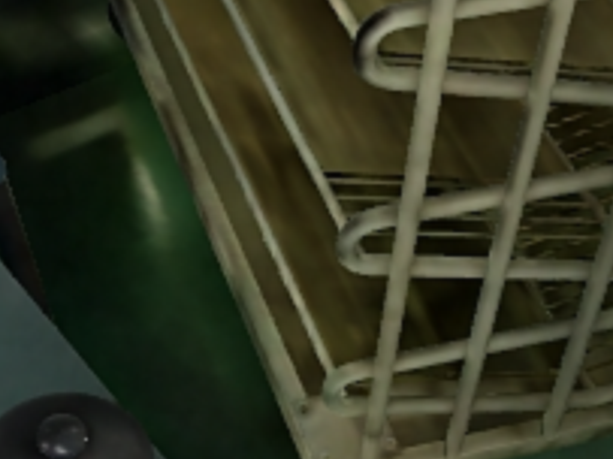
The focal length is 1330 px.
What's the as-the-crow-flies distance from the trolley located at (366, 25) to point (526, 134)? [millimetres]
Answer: 188
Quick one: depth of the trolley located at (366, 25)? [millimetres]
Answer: 1028
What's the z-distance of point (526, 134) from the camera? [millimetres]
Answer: 1134
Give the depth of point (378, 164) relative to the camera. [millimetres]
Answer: 1333
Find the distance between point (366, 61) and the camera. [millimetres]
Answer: 1043
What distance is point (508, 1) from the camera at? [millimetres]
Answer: 1052
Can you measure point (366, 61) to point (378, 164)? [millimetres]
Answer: 299
